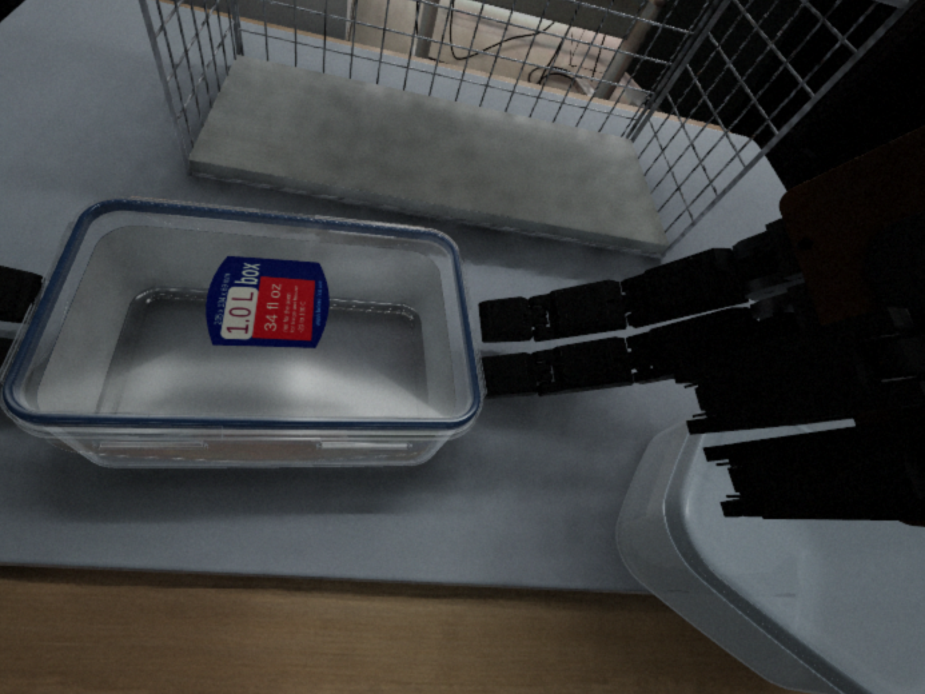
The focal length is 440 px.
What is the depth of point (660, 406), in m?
0.305
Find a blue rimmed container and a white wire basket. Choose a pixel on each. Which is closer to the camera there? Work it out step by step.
Blue rimmed container: at (401, 346), depth ≈ 20.6 cm
White wire basket: at (287, 106), depth ≈ 37.2 cm
Comparison: 20.6 < 37.2
Closer to the camera: blue rimmed container
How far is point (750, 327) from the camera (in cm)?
20.0
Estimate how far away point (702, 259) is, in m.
0.210
